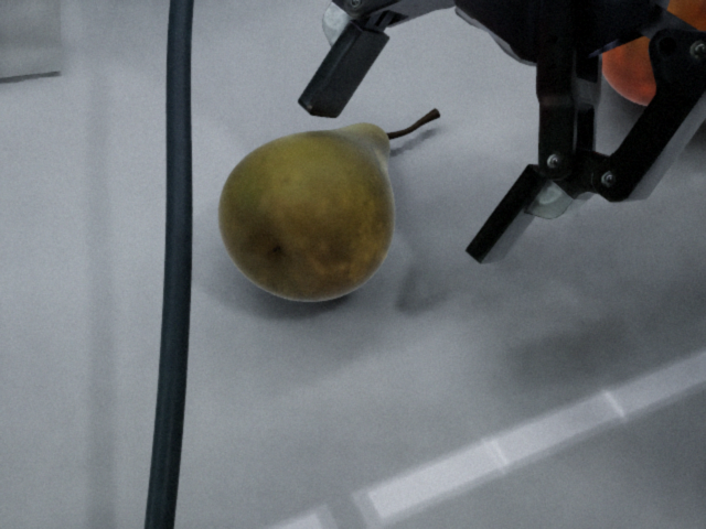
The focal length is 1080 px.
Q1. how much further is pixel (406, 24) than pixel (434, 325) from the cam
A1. 127 mm

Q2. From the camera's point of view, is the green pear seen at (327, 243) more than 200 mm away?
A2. yes

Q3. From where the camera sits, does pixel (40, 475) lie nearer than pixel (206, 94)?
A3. yes

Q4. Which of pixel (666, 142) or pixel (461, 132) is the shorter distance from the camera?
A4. pixel (666, 142)

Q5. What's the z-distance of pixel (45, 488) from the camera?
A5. 370 mm

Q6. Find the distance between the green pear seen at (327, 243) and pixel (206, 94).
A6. 160 mm

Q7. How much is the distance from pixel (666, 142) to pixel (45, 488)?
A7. 235 mm

